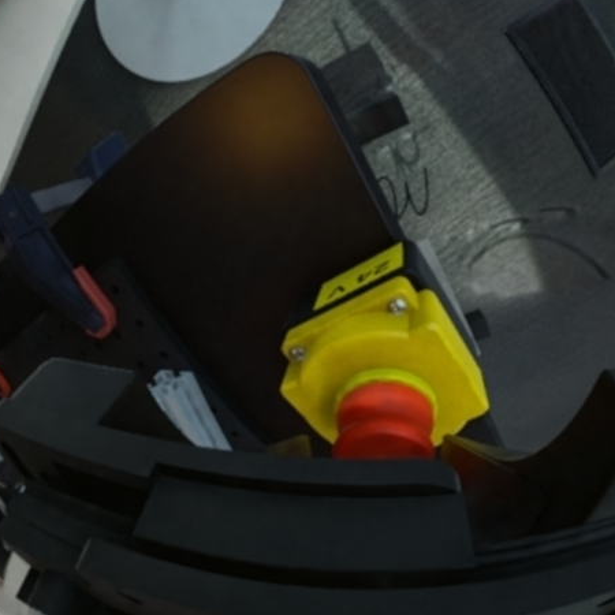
From the lens, pixel <375, 168> is about 0.95 metres away.
Seen from the camera, the emergency stop button at pixel <413, 388> lies at a depth of 0.14 metres.
The image puts pixel <242, 384> at a depth of 0.25 metres.
The camera's distance to pixel <209, 149> comes out to 0.17 metres.
The nearer to the camera, of pixel <0, 176> and pixel <599, 174>, is pixel <0, 176>.
